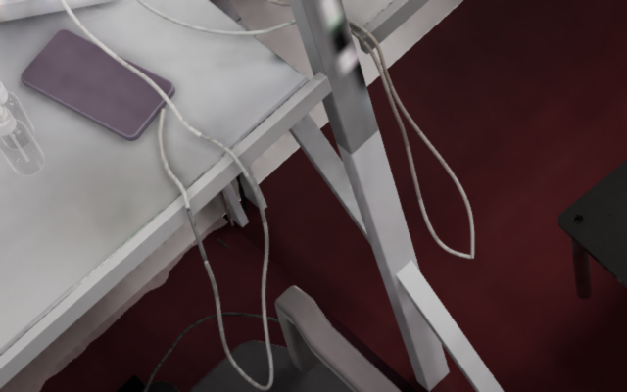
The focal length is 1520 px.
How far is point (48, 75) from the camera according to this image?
57.14 inches

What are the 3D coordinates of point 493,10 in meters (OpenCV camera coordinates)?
(0.273, -0.282, 2.316)

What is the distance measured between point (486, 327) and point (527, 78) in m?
0.406

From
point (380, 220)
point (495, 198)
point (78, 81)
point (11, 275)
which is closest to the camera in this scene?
point (11, 275)

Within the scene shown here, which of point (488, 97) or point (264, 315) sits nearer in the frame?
point (264, 315)

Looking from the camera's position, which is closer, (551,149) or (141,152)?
(141,152)

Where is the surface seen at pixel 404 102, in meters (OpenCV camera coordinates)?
(0.135, -0.139, 2.262)

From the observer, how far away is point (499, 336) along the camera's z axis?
2.040m

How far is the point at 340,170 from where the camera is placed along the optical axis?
1.687 meters

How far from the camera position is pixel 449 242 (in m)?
2.127

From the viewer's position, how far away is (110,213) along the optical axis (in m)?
1.368

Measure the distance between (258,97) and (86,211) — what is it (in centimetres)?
18.8

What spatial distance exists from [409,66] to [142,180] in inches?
38.56

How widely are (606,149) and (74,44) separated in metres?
0.947

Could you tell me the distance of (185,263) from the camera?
7.192 feet

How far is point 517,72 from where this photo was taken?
7.382 ft

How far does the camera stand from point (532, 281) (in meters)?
2.072
